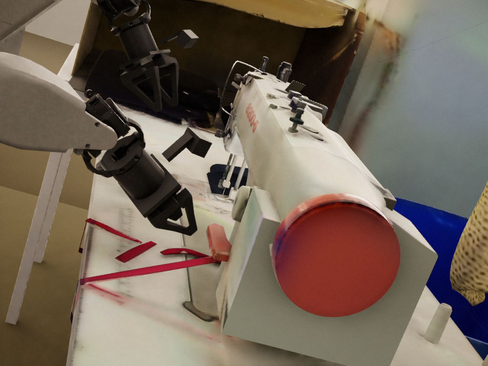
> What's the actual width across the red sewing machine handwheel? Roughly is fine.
5 inches
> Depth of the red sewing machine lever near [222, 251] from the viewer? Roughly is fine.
38 inches
